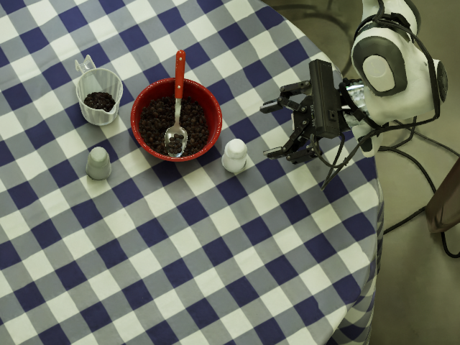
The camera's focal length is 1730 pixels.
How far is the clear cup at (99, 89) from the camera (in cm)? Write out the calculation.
True span ≈ 10.8 cm
Endpoints: (98, 68), (101, 125)
Span in pixels = √((101 - 98)² + (125 - 68)²) = 57 px
Distance = focal length · true span / span in pixels = 1730 · 10.8 / 57 = 327.8 cm
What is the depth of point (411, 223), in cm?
388.8
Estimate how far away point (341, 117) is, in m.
2.931
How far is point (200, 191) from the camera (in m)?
3.079
